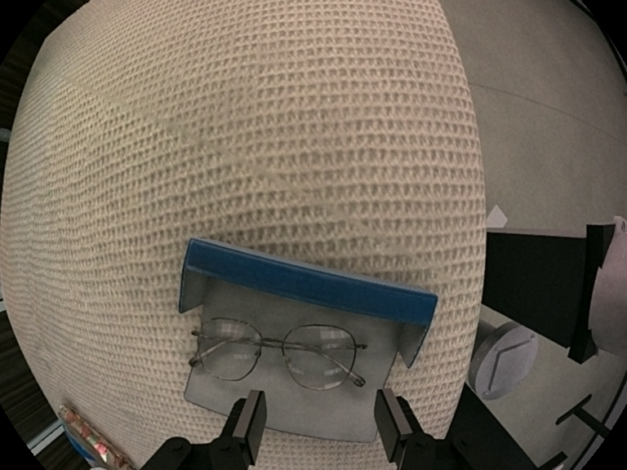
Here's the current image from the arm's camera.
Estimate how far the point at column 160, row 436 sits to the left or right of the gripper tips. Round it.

From here, 19 cm to the left.

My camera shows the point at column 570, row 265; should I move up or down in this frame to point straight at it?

Up, in the image.

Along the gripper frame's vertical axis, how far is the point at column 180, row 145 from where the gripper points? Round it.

That's 16 cm up, gripper frame.

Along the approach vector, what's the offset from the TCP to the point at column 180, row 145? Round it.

It's 7 cm.

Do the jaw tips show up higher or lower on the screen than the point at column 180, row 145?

In the photo, the jaw tips appear lower than the point at column 180, row 145.

